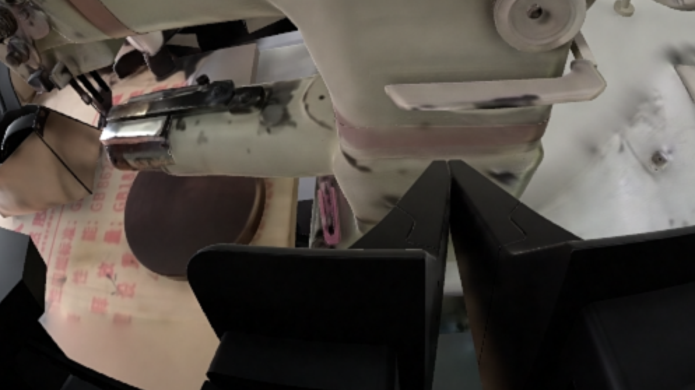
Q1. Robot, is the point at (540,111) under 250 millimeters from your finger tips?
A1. Yes

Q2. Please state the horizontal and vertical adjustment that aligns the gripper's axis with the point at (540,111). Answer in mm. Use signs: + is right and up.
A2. 66, -16

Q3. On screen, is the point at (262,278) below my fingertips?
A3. Yes

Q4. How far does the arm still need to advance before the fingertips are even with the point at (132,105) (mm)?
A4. 176

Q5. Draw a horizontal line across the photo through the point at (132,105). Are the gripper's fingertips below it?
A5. Yes

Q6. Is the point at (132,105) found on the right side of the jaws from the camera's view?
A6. No

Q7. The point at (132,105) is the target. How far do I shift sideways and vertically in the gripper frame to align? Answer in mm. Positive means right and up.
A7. -273, -38

